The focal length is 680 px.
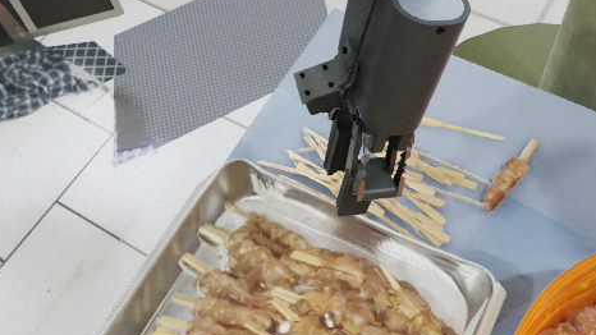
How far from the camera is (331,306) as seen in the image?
64.8 centimetres

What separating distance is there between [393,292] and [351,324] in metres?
0.052

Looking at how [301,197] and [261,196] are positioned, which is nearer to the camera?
[301,197]

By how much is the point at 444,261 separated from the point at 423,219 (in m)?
0.079

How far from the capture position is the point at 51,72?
1800 mm

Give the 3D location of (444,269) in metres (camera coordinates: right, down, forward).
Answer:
(0.141, 0.098, 0.660)

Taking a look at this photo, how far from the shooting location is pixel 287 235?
70.4cm

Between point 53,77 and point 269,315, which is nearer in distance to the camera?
point 269,315

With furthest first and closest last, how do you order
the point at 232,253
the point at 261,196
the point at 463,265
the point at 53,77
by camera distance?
the point at 53,77
the point at 261,196
the point at 232,253
the point at 463,265

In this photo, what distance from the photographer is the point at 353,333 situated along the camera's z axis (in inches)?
25.44

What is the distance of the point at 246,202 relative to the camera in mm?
747

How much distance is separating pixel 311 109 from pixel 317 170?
0.978ft

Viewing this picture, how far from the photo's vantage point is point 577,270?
20.92 inches

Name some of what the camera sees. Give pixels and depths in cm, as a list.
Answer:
- finished skewer (416, 333): 63.6 cm
- meat skewer (494, 191): 71.2 cm

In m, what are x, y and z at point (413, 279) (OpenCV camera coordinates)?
(0.116, 0.112, 0.688)

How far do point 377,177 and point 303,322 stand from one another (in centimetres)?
22.7

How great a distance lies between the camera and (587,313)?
1.964 ft

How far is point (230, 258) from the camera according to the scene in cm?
68.7
